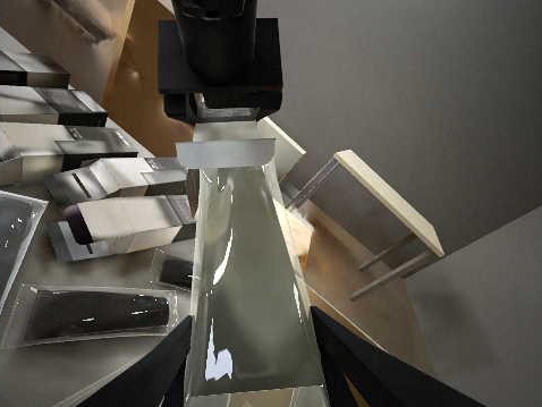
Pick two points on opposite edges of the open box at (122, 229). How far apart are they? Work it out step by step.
Physical size: about 7.8 cm
Endpoints: (118, 197), (126, 252)
Apparent size = sqrt((126 - 118)^2 + (252 - 197)^2) = 56 px
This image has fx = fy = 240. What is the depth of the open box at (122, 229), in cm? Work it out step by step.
Distance = focal length * physical size / apparent size = 240 * 7.8 / 56 = 33.4 cm
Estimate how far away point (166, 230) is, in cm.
36.4
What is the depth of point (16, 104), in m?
0.344
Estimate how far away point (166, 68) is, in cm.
20.1
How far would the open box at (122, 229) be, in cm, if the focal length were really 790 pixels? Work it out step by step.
Distance = focal length * physical size / apparent size = 790 * 7.8 / 56 = 110.0 cm
